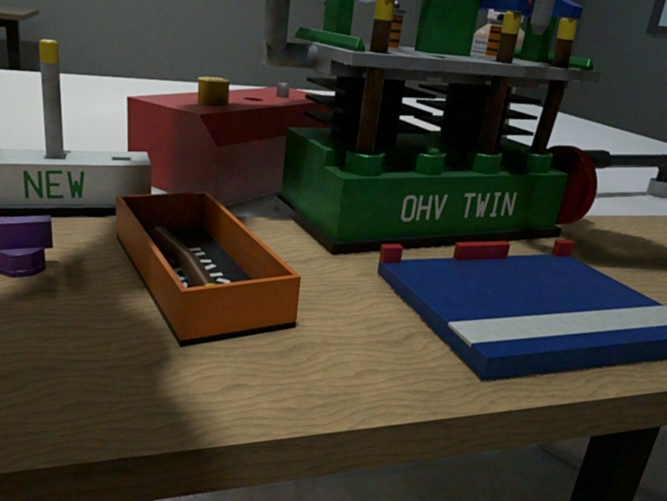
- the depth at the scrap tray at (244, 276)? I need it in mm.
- approximately 363 mm
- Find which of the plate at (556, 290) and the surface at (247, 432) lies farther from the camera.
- the plate at (556, 290)
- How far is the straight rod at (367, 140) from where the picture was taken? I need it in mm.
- approximately 415 mm
